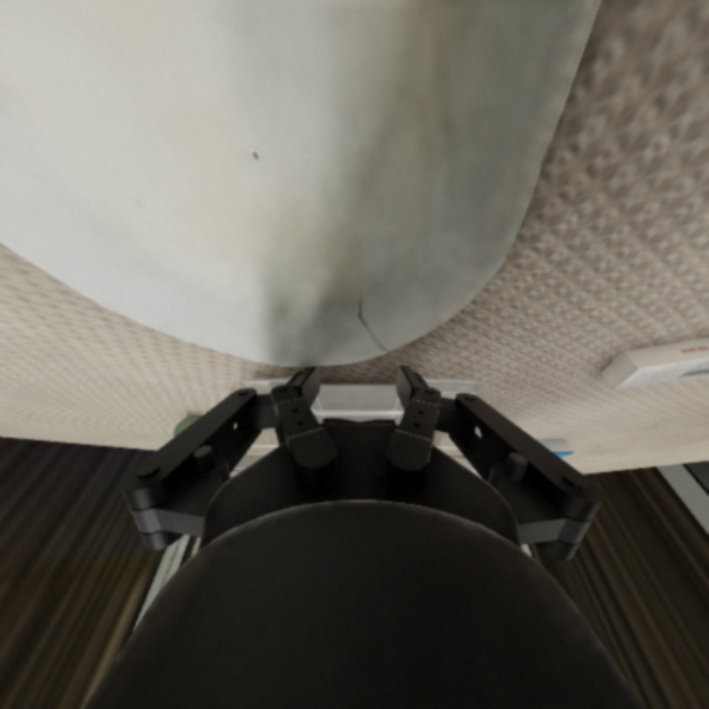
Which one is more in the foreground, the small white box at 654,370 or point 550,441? The small white box at 654,370
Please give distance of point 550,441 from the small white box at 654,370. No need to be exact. 23 centimeters
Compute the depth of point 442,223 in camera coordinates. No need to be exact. 8 centimeters
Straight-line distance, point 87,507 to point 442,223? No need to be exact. 85 centimeters
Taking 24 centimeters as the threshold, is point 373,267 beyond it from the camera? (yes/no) No
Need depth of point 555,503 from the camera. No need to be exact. 6 centimeters
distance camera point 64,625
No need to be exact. 40 centimeters
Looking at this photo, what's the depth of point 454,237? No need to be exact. 8 centimeters
